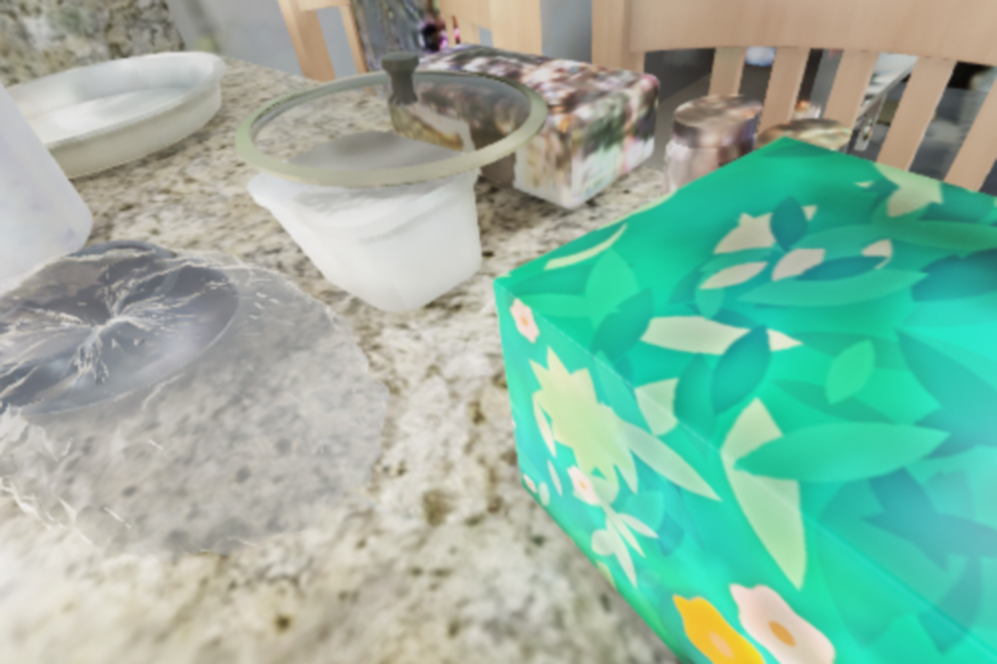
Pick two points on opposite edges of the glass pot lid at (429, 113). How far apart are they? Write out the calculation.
Physical size ~ 16.7 cm
Opposite edges: (234, 146), (539, 95)
Apparent size = sqrt((539 - 234)**2 + (146 - 95)**2) = 309 px
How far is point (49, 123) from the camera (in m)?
0.581
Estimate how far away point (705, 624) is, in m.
0.127
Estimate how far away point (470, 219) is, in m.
0.274
